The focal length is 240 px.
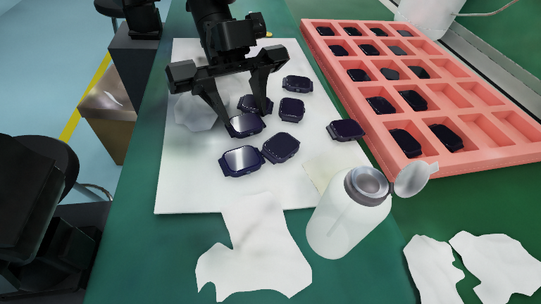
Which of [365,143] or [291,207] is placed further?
[365,143]

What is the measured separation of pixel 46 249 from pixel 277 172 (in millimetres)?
248

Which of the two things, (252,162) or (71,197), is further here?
(71,197)

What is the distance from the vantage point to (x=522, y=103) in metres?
0.557

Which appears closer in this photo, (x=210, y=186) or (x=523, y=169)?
(x=210, y=186)

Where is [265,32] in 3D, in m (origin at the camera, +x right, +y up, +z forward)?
(-0.006, 0.159, 0.318)

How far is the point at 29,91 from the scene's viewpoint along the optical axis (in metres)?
1.478

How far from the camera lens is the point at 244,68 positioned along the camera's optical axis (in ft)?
1.231

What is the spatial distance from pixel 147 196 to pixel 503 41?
0.857 m

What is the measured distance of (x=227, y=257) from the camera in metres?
0.261

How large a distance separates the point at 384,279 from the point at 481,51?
2.322 feet

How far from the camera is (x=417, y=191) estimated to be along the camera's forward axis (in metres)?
0.166

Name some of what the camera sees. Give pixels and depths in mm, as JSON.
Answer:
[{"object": "translucent bottle", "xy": [342, 204], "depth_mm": 198}, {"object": "white wipe", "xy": [419, 254], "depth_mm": 287}, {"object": "dark watch", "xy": [296, 80], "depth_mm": 470}]

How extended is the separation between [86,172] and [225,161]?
1174 mm

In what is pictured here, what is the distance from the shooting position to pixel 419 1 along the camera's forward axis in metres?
0.675

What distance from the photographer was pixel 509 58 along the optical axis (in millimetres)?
582

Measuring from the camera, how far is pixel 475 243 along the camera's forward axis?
314 millimetres

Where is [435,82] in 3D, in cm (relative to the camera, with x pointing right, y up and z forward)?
(35.2, 14.8, 50.8)
